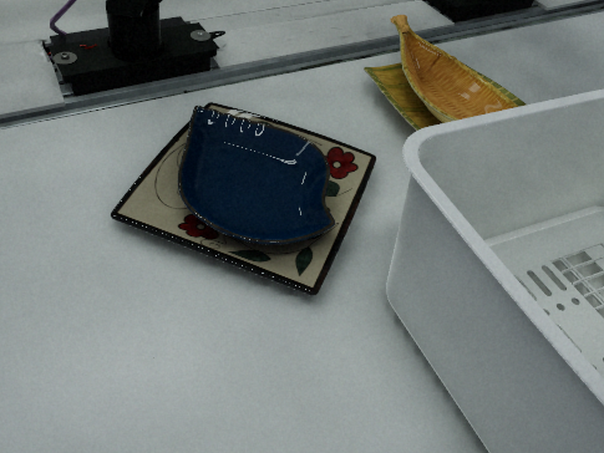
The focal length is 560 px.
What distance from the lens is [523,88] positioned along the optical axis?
2.656 ft

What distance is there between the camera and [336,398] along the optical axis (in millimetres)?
449

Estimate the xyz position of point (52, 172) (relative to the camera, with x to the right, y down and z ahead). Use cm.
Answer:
(-26.0, -5.7, 57.7)

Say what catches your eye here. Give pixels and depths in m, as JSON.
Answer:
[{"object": "dark blue container", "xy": [231, 192], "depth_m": 0.568}, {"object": "orange leaf shaped dish", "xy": [445, 80], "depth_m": 0.742}]

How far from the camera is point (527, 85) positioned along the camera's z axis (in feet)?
2.68

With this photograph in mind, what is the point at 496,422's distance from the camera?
0.40 m

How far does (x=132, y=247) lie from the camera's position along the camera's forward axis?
0.52 meters

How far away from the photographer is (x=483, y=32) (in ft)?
3.10

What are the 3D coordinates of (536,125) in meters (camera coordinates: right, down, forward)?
(0.193, -0.084, 0.469)

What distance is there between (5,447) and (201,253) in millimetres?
214

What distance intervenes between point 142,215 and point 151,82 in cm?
25.1

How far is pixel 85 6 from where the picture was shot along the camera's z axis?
80.4cm

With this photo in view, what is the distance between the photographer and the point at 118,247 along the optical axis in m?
0.52

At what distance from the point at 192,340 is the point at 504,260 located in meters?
0.31

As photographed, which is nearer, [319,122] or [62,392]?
[62,392]

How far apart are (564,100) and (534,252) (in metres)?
0.16

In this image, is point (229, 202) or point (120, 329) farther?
point (229, 202)

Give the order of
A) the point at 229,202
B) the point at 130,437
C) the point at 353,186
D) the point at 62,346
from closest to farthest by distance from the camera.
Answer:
the point at 130,437 → the point at 62,346 → the point at 229,202 → the point at 353,186
